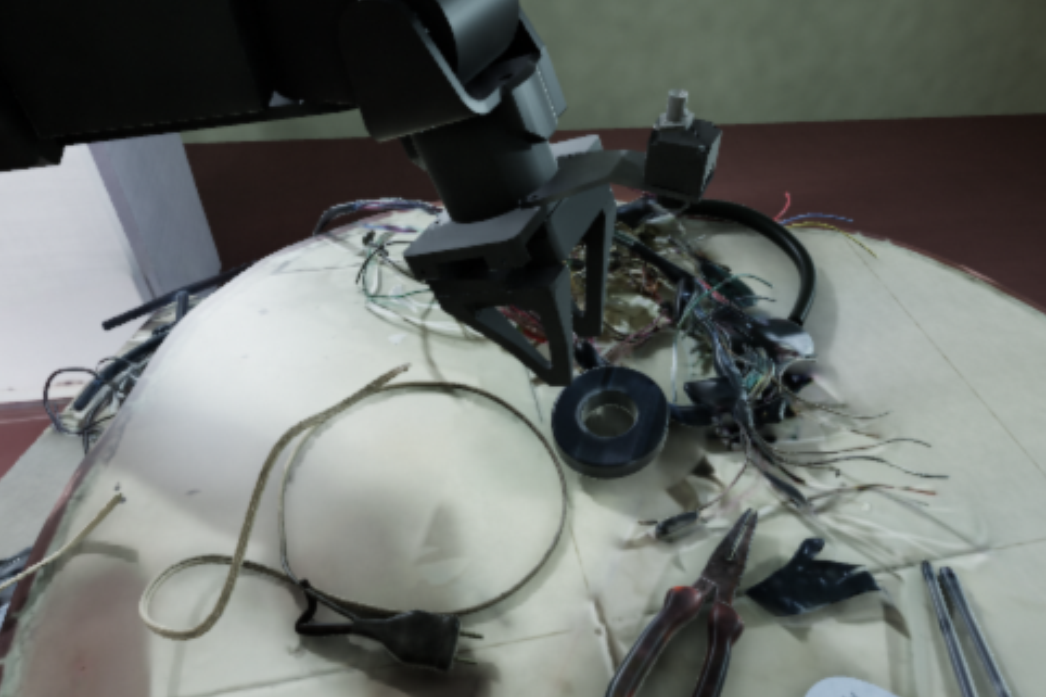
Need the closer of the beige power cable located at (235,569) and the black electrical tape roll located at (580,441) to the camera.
the beige power cable
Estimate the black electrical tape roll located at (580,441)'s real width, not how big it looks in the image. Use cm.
7.0 cm
